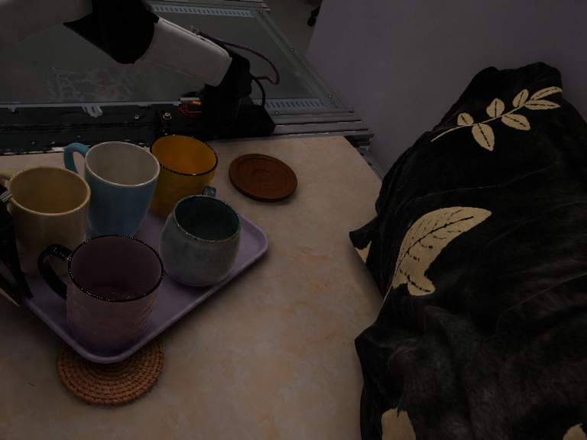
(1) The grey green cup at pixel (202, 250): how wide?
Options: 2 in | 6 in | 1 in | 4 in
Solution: 4 in
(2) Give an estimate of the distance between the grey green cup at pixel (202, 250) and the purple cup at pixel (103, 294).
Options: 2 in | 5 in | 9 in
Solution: 5 in
